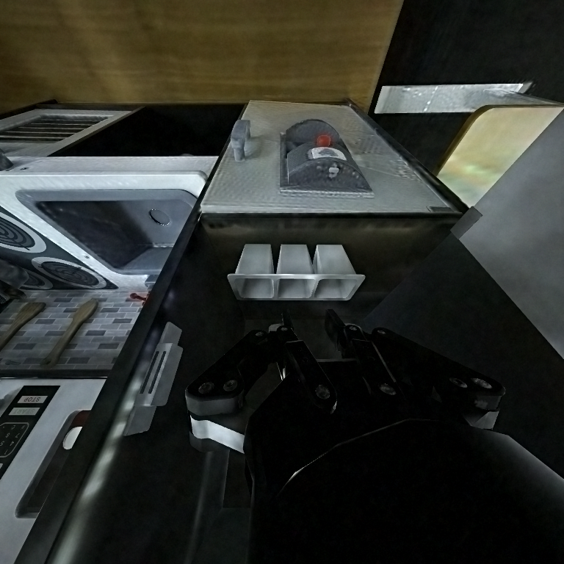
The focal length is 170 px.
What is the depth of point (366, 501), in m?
0.03
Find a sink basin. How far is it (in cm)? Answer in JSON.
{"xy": [116, 239], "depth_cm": 35.6}
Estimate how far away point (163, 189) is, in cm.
22.5
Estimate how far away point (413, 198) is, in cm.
20.1
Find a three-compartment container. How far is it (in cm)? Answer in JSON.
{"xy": [297, 281], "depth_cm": 21.1}
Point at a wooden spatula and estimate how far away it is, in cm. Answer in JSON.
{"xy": [29, 308], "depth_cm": 40.9}
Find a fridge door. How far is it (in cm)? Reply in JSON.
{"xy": [303, 141], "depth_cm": 29.4}
